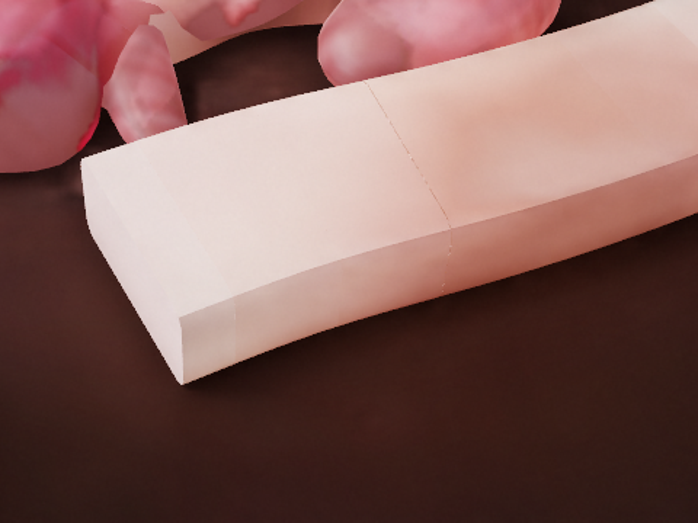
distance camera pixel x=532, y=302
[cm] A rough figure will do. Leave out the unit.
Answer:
24
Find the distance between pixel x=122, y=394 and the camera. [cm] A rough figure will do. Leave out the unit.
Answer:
22
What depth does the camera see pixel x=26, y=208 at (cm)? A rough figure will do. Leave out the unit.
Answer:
25
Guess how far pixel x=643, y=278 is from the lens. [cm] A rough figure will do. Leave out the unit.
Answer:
25
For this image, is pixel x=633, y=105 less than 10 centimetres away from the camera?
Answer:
nope
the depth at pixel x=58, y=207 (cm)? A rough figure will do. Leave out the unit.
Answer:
25
